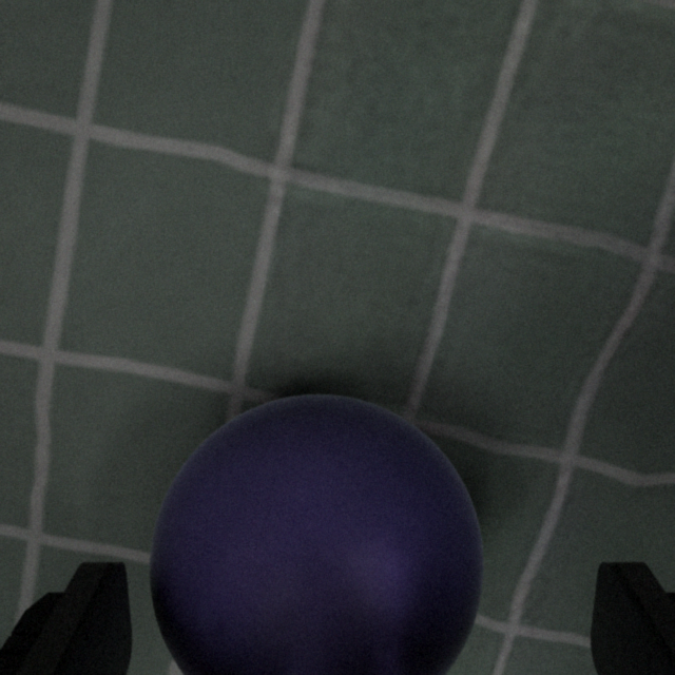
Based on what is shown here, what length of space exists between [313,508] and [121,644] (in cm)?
4.7

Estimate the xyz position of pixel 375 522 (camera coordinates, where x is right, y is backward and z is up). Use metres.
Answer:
(0.006, -0.116, -0.029)

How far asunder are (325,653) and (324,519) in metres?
0.020

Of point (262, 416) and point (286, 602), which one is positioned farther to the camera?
point (262, 416)

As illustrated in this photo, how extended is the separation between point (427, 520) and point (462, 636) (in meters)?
0.023

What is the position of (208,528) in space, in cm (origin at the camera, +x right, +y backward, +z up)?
(-2.1, -11.8, -3.0)

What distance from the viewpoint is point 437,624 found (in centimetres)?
11.9

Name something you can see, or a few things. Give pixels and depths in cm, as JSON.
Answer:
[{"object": "purple ball", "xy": [300, 558], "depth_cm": 11.2}]

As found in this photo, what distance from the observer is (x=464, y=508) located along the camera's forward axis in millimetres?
130

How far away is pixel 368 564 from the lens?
0.113 m

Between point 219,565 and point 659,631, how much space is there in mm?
68

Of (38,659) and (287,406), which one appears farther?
(287,406)

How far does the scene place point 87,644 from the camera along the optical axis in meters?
0.113

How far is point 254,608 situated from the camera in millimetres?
112

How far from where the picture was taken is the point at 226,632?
0.114 meters

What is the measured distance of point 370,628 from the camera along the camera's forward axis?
112mm

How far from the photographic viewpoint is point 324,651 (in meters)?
0.112
